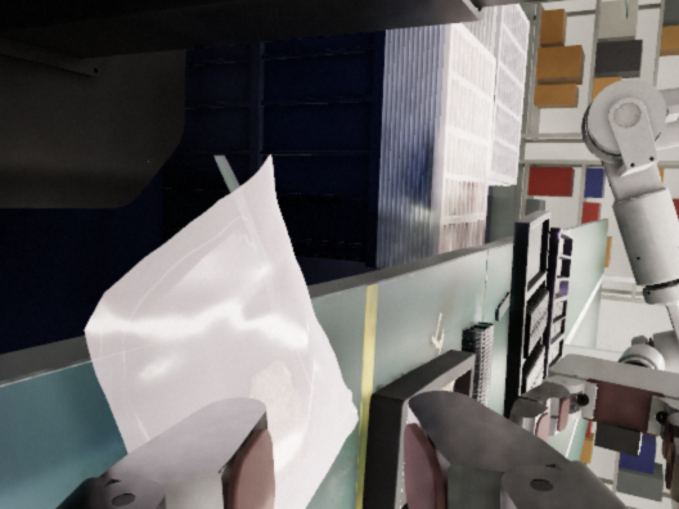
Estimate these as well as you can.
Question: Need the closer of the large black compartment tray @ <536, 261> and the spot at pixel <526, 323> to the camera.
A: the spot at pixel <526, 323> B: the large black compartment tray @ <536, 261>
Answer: A

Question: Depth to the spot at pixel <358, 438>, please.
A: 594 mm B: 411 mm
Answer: B

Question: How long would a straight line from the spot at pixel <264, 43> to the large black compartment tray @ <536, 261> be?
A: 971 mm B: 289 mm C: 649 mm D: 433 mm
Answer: C

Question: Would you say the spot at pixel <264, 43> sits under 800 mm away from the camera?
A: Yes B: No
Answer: B

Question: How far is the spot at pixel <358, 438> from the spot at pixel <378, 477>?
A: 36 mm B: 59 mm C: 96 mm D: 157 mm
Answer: A

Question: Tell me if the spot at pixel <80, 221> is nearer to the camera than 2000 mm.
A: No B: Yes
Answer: B

